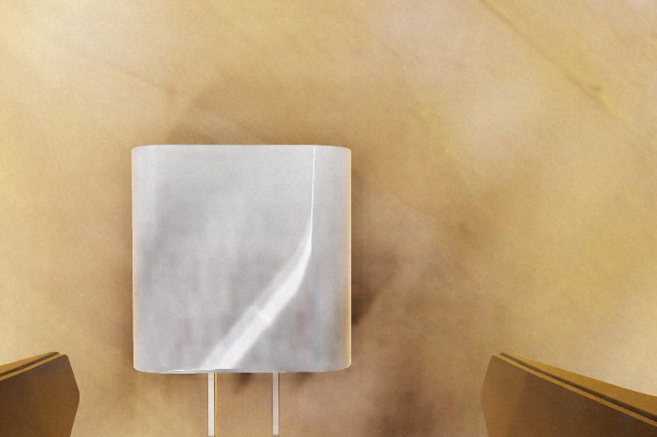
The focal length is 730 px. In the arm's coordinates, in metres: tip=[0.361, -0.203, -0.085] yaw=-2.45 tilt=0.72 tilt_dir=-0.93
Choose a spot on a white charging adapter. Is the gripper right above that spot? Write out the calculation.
White charging adapter: pixel (253, 249)
Spot straight below the gripper: (278, 361)
Error right in the image: about -0.004 m
Error up in the image: about 0.020 m
Image right, in the arm's axes = (cos(yaw), sin(yaw)) = (cos(-2.45), sin(-2.45)) = (-0.770, -0.638)
Image up, in the arm's axes = (-sin(yaw), cos(yaw)) = (0.638, -0.770)
Move = error right * image right + error up * image up = -0.004 * (-0.770, -0.638) + 0.020 * (0.638, -0.770) = (0.016, -0.013) m
New position = tip + move = (0.361, -0.203) + (0.016, -0.013) = (0.377, -0.216) m
Distance to move = sqrt(0.016^2 + (-0.013)^2) = 0.021 m
Lined up (within 0.02 m)? 0.021 >= 0.02, so no
